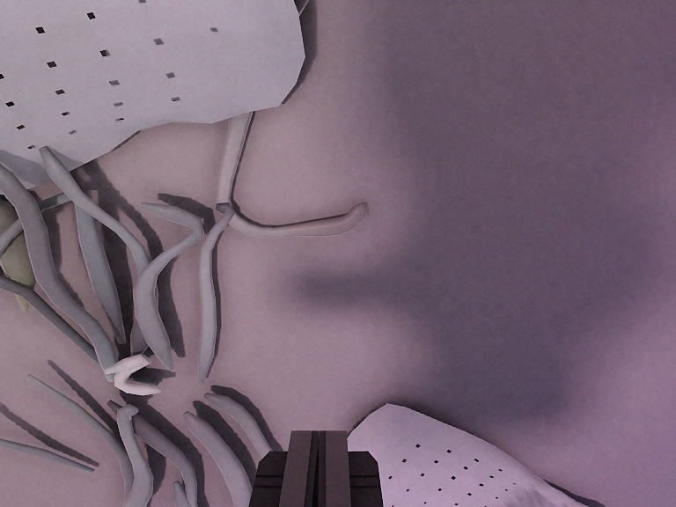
**Question:** Camera distance of point x=41, y=122? I need it in m.
**Answer:** Approx. 0.227 m

**Question:** Please tell me the depth of the thin grey strand at pixel x=297, y=230 as seen from the camera. I need it in m.
**Answer:** Approx. 0.274 m

**Question:** Out of point x=260, y=21 and point x=112, y=407, which is closer in?
**Answer:** Point x=260, y=21

